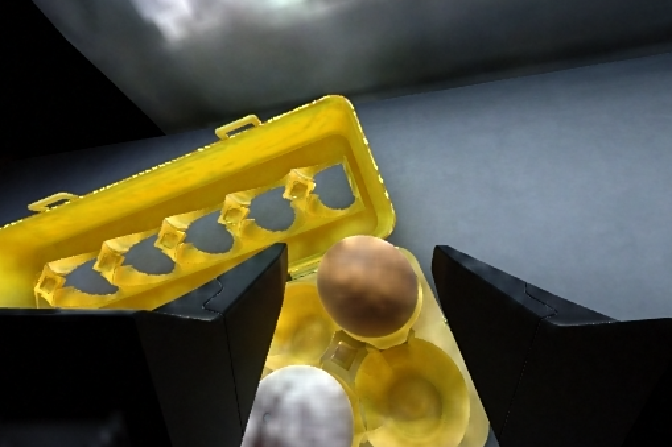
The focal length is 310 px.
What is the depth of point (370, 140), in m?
0.264
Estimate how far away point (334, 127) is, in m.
0.210
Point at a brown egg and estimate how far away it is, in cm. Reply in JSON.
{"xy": [359, 281], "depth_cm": 11.8}
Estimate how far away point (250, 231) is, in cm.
19.5
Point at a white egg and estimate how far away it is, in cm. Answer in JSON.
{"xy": [302, 402], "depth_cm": 10.3}
